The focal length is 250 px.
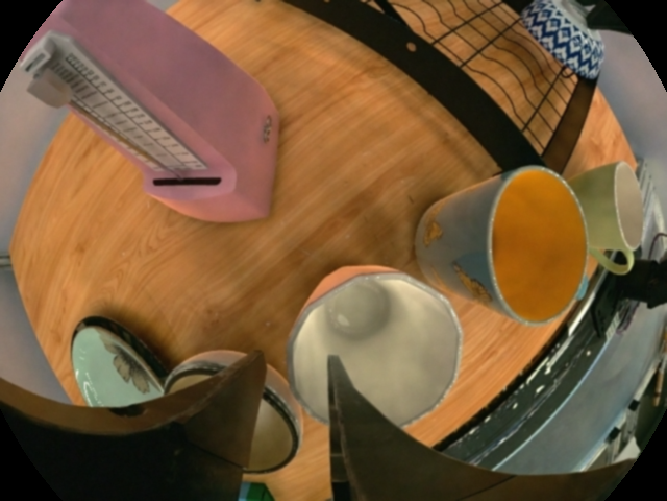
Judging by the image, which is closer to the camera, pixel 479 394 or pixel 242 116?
pixel 242 116

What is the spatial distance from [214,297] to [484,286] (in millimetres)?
213

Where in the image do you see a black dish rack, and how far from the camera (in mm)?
[353,14], 151 mm

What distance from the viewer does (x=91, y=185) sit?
0.691ft

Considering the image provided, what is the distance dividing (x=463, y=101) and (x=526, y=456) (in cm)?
48.8

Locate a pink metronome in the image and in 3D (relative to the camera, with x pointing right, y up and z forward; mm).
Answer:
(161, 82), at (-70, 68, 70)

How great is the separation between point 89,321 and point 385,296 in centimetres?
33.0

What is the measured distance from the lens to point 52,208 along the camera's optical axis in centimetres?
21.1

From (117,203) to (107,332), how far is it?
5.62 inches

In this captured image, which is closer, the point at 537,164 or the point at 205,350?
the point at 537,164

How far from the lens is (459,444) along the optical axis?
0.712ft

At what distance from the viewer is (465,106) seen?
0.532 ft

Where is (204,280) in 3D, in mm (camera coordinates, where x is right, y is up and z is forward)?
(-119, -27, 214)

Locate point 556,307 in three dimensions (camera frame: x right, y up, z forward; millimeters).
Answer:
(130, -33, 105)

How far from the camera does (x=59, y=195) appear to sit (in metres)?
0.211

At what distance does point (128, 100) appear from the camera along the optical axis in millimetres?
65

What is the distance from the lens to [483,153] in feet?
0.692

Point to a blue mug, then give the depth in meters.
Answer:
(484,262), 0.102 meters

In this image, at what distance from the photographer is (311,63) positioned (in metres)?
0.208
